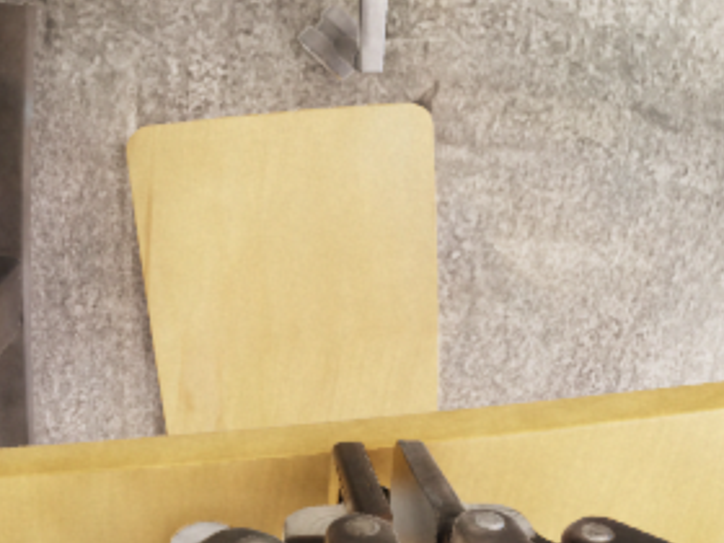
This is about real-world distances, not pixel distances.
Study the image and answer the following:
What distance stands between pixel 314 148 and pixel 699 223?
1.587 ft

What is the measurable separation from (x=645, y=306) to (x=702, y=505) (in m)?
0.792

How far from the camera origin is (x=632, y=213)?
90.8 cm

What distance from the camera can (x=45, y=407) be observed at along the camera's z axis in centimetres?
87.0

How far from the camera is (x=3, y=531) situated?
17.1 centimetres

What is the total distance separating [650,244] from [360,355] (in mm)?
379

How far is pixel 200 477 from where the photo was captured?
0.173m

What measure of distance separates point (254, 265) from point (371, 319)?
0.143 metres

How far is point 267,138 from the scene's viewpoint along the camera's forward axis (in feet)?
2.642

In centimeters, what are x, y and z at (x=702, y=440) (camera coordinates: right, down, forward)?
(8.9, 4.1, 18.9)

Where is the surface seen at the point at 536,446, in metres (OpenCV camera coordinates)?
(0.042, 0.040, 0.182)

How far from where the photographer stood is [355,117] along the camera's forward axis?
0.813 metres

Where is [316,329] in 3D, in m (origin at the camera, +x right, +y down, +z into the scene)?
(-0.050, 0.064, 0.872)

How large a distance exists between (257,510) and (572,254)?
786 millimetres

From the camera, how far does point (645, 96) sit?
34.25 inches

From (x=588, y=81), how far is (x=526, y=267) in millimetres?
226

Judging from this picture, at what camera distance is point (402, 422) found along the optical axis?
0.187 meters

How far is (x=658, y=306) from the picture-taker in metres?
0.947
